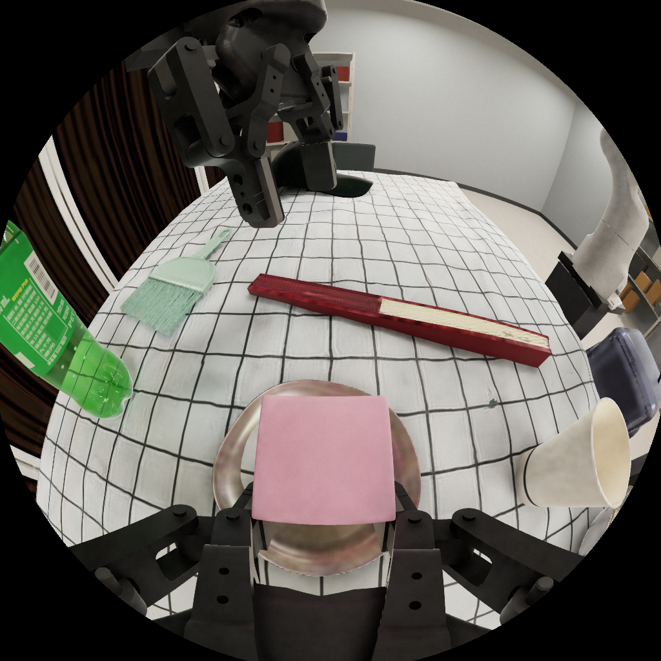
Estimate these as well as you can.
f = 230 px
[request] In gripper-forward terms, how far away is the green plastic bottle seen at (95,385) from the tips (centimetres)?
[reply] 1.5
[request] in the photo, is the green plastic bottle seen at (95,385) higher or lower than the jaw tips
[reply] higher
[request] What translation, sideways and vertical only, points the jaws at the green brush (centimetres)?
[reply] left: 15.9 and up: 15.4
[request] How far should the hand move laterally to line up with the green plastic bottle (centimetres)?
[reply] left: 18.0
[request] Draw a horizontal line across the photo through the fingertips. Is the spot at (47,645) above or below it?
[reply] below
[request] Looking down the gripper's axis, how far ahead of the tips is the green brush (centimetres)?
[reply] 12.6
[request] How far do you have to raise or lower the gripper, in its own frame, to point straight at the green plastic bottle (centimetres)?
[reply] up: 3.8
